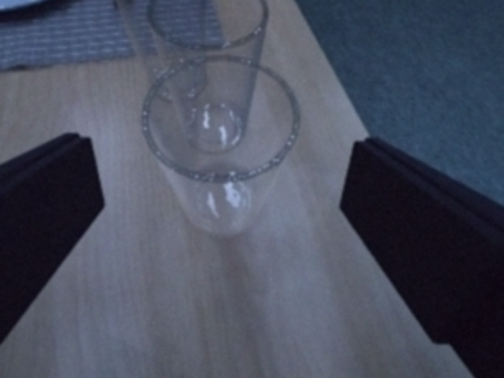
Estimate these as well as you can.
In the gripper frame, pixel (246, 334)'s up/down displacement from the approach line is 0.130 m down.
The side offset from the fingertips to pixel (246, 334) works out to 0.012 m right.
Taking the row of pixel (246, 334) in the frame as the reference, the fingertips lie above it.
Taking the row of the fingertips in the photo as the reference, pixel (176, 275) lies below it.
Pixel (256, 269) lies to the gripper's right.
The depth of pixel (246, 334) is 0.161 m.
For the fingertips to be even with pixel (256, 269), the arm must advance 0.065 m.
